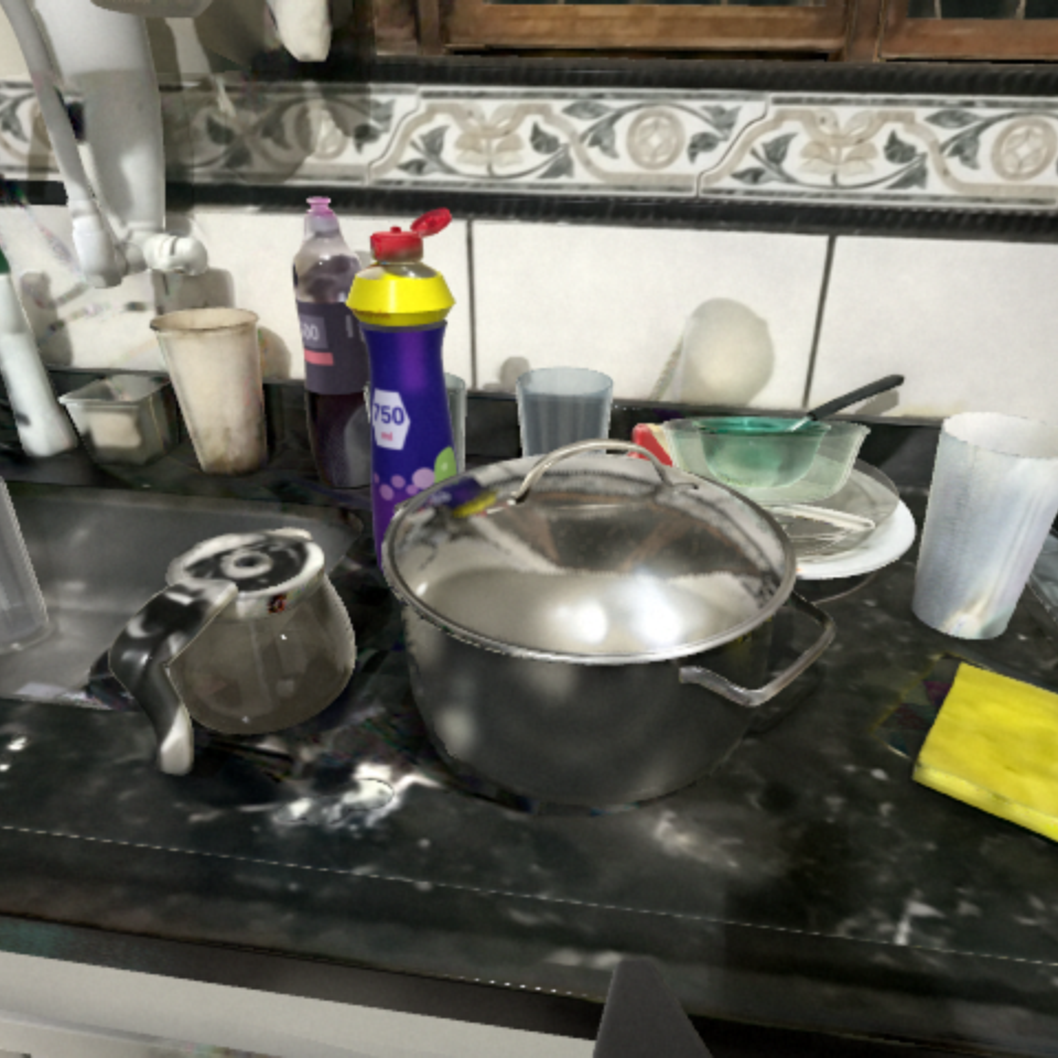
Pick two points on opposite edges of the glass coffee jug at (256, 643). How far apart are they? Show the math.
Real size: about 12.7 cm
Edge pixels: (134, 698), (343, 605)
Apparent size = sqrt((343 - 134)^2 + (698 - 605)^2) = 229 px
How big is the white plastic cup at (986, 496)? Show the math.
Real size: about 16.5 cm
Edge pixels: (929, 625), (1022, 416)
Apparent size = sqrt((1022 - 929)^2 + (625 - 416)^2) = 229 px
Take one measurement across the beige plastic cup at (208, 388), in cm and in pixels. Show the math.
Real size: about 17.3 cm
Edge pixels: (204, 308), (214, 476)
Apparent size = sqrt((214 - 204)^2 + (476 - 308)^2) = 168 px
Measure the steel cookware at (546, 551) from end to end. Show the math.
Real size: about 23.0 cm
Edge pixels: (381, 551), (795, 551)
Apparent size = 795 - 381 = 414 px
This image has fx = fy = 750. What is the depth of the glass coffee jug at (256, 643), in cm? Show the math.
Distance = focal length * real size / apparent size = 750 * 12.7 / 229 = 41.6 cm
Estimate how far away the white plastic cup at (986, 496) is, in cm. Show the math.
Distance = focal length * real size / apparent size = 750 * 16.5 / 229 = 54.0 cm
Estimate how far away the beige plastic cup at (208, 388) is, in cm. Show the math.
Distance = focal length * real size / apparent size = 750 * 17.3 / 168 = 77.2 cm
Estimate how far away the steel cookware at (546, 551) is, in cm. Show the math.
Distance = focal length * real size / apparent size = 750 * 23.0 / 414 = 41.7 cm
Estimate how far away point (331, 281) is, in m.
0.670
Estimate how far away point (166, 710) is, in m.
0.383
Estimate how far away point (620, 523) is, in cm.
38.9
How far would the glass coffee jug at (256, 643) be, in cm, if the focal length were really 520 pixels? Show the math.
Distance = focal length * real size / apparent size = 520 * 12.7 / 229 = 28.8 cm
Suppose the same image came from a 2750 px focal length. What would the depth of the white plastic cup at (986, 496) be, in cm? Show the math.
Distance = focal length * real size / apparent size = 2750 * 16.5 / 229 = 198.1 cm
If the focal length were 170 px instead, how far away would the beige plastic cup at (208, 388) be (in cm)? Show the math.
Distance = focal length * real size / apparent size = 170 * 17.3 / 168 = 17.5 cm
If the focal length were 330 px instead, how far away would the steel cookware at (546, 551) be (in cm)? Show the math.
Distance = focal length * real size / apparent size = 330 * 23.0 / 414 = 18.3 cm
